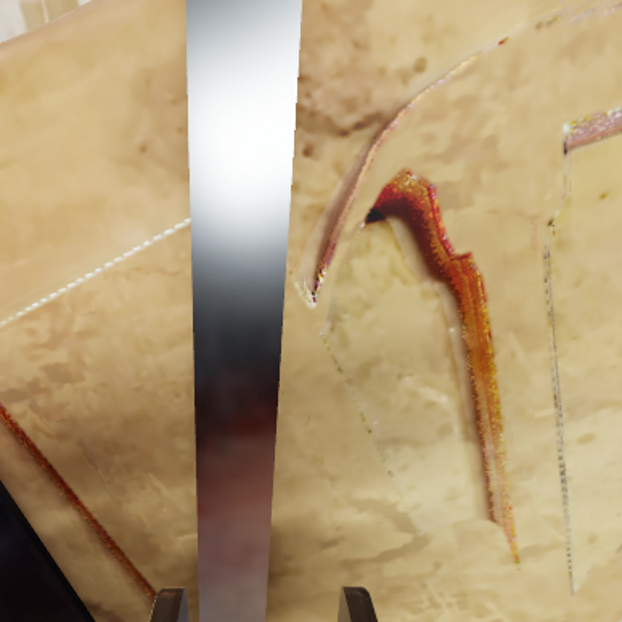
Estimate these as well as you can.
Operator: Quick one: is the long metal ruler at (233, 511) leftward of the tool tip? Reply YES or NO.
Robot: YES.
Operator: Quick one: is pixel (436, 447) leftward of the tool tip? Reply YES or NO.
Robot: NO.
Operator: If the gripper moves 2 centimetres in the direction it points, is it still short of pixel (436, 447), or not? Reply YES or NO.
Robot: YES.
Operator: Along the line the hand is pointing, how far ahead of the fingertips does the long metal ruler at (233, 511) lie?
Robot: 3.3 centimetres.
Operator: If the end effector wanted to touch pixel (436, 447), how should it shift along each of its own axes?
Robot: 5.7 centimetres to the right, 2.7 centimetres up, 3.2 centimetres forward.
